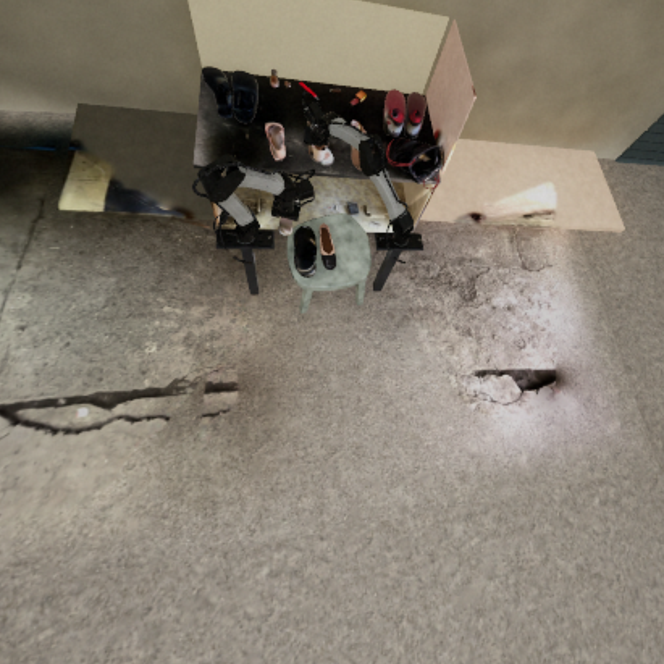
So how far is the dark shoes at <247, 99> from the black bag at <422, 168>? They're about 2.8 ft apart.
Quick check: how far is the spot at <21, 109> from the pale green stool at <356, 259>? Around 6.6 ft, point to point.
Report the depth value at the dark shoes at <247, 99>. 5.9 ft, roughly.
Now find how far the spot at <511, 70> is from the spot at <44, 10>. Roughly 7.4 ft.
